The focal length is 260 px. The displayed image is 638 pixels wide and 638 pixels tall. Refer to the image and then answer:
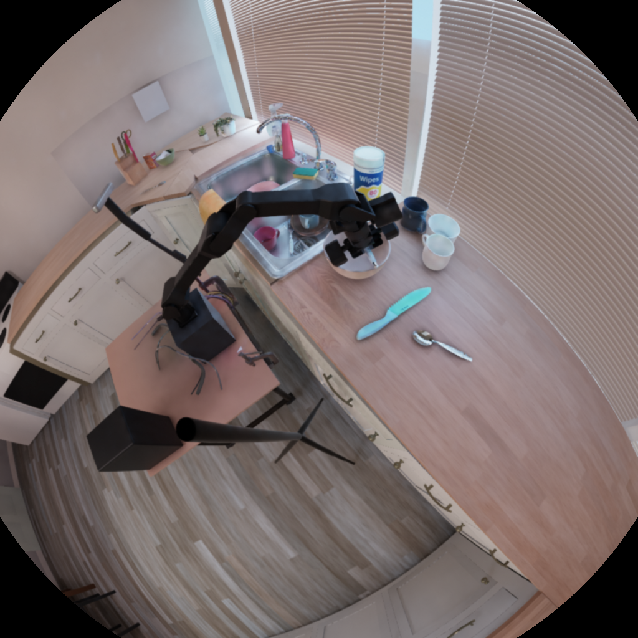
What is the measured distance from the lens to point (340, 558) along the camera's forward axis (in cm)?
104.2

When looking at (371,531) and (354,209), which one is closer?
(354,209)

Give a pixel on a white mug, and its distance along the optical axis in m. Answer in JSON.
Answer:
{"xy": [442, 248], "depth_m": 0.741}

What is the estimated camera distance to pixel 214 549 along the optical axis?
108.7cm

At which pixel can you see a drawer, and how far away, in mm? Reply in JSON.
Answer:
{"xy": [330, 375], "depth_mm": 793}

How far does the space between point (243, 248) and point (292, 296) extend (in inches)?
10.74

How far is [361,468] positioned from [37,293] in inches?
91.96

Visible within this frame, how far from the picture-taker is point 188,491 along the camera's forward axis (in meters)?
1.28

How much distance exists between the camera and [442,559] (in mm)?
832

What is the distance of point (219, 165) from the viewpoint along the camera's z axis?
3.759 feet

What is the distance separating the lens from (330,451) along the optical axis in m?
1.01

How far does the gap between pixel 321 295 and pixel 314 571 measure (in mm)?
1580

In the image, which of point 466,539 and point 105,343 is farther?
point 105,343

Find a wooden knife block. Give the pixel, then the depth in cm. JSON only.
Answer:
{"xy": [129, 162], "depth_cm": 113.5}

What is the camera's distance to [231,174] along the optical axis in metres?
1.15

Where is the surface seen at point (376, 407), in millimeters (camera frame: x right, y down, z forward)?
(139, 216, 598)

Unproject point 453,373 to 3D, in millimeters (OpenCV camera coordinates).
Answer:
(354, 144, 609)

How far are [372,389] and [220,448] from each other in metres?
1.26

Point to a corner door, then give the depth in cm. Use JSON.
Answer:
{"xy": [180, 227], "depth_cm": 127.8}

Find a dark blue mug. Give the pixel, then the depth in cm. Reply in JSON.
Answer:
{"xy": [418, 215], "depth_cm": 76.4}

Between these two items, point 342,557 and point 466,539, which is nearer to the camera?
point 466,539

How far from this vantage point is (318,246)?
0.82 metres
